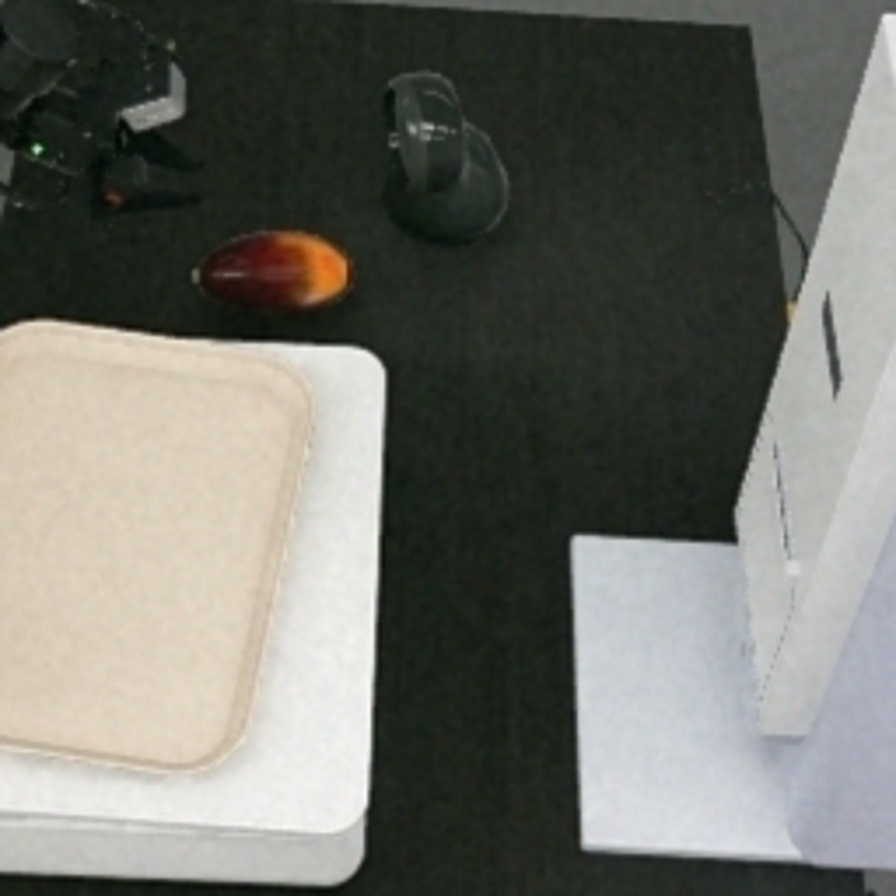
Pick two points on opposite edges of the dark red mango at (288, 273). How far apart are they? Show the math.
True span ~ 12.7 cm
Opposite edges: (192, 273), (352, 273)
Apparent span = 352 - 192 = 160 px
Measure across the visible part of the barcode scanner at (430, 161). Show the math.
True span ~ 8.9 cm
Opposite edges: (388, 161), (497, 161)
Apparent span = 497 - 388 = 109 px
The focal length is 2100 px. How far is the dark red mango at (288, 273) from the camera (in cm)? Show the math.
Depth = focal length * true span / apparent span = 2100 * 12.7 / 160 = 166.7 cm
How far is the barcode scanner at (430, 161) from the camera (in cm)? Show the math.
Depth = focal length * true span / apparent span = 2100 * 8.9 / 109 = 171.5 cm
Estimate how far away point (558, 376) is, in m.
1.66
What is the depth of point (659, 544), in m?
1.54
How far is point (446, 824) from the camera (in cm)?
139.1
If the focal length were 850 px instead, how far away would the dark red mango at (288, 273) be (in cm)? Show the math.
Depth = focal length * true span / apparent span = 850 * 12.7 / 160 = 67.5 cm
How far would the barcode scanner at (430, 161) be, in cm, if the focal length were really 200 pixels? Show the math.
Depth = focal length * true span / apparent span = 200 * 8.9 / 109 = 16.3 cm
